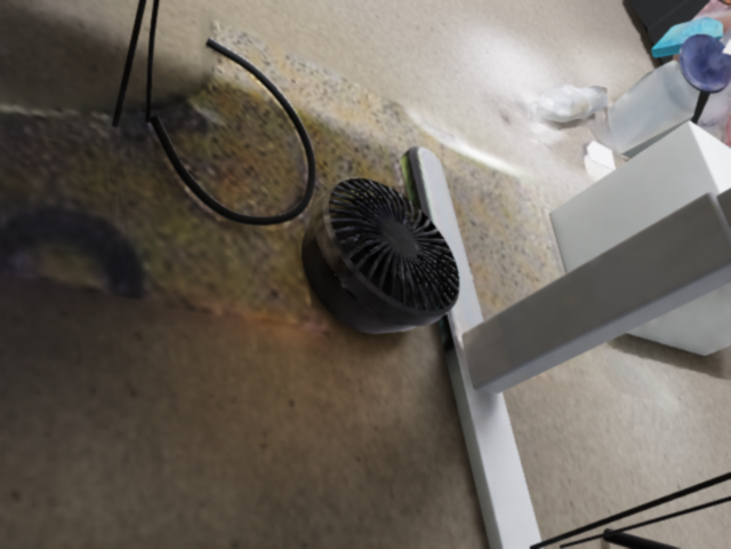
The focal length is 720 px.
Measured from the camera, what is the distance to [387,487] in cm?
79.3

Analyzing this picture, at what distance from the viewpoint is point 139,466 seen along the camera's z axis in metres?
0.630

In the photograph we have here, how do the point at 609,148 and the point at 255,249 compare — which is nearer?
the point at 255,249

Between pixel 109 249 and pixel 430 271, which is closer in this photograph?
pixel 109 249

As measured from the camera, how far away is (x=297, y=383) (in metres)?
0.781

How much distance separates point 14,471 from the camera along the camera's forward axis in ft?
1.855

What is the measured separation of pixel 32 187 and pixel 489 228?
2.333 feet

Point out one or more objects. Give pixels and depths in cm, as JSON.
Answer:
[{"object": "floor fan", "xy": [353, 245], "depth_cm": 85.8}]

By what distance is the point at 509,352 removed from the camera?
87.5 centimetres

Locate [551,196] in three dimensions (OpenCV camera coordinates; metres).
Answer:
(0.351, -0.148, 1.370)

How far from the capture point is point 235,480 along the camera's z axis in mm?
681

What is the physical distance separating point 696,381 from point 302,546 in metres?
0.987

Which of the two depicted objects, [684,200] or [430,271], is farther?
[684,200]

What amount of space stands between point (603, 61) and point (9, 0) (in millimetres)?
1569

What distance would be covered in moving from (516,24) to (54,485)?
56.99 inches

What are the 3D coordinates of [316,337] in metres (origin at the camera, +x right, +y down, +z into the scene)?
(-0.056, 0.073, 0.830)

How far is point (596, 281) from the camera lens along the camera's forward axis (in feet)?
2.620

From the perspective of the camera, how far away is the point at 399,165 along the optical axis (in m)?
1.098
